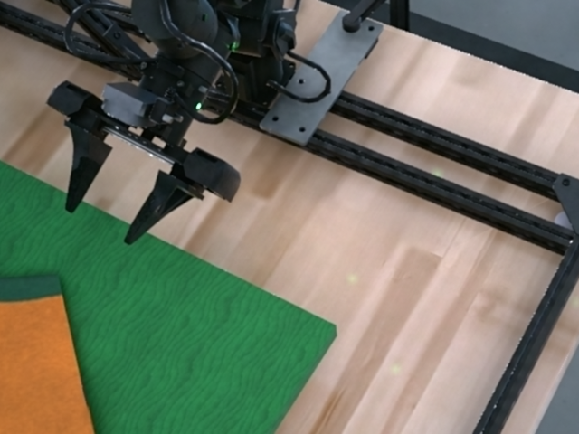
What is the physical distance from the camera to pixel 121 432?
104.4cm

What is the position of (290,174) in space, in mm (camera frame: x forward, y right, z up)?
(1275, 1, 43)

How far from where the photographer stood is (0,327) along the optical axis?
1.098m

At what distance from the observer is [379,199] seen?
1.250m

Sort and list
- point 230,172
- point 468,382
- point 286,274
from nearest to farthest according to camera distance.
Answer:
point 230,172, point 468,382, point 286,274

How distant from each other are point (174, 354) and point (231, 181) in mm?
158

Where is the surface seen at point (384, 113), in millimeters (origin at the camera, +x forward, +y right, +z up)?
(1289, 99, 107)

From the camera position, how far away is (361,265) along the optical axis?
3.966 ft

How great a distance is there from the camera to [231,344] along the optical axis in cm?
108.2

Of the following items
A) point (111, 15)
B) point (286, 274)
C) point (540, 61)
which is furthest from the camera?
point (540, 61)

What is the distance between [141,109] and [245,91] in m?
0.254

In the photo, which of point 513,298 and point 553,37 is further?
point 553,37

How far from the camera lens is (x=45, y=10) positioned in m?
1.430

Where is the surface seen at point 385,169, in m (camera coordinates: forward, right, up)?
(1.245, 0.096, 0.047)

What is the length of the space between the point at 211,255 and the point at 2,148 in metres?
0.269

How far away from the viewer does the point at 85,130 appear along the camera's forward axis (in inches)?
42.61

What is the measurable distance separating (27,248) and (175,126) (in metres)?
0.193

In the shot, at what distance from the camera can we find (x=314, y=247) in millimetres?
1225

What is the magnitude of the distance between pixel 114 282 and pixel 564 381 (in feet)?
3.540

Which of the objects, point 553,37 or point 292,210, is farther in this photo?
point 553,37

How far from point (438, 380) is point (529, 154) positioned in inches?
10.71

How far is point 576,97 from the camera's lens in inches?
51.24

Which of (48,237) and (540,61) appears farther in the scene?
(540,61)
